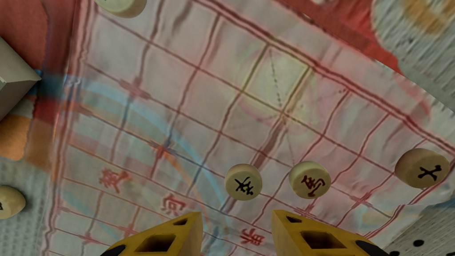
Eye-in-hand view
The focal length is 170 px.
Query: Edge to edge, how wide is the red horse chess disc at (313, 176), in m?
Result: Approximately 0.027 m.
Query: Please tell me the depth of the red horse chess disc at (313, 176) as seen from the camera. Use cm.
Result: Roughly 10.9 cm.
